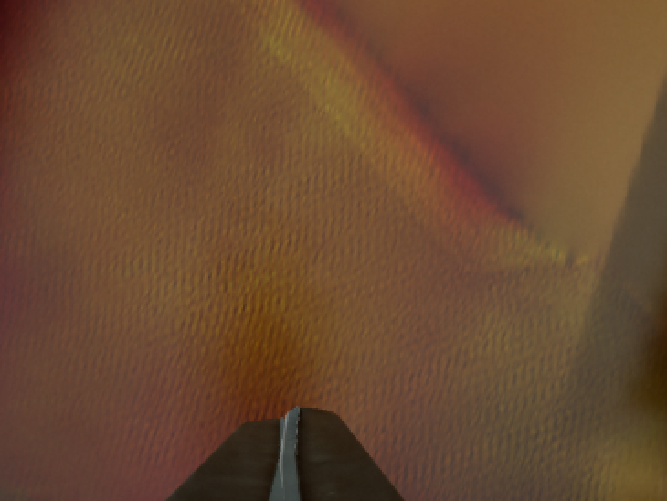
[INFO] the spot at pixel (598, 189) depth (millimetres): 370
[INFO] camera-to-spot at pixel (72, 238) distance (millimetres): 350
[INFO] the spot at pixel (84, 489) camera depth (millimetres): 345
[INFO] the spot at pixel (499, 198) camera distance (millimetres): 366
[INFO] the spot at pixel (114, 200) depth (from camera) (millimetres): 352
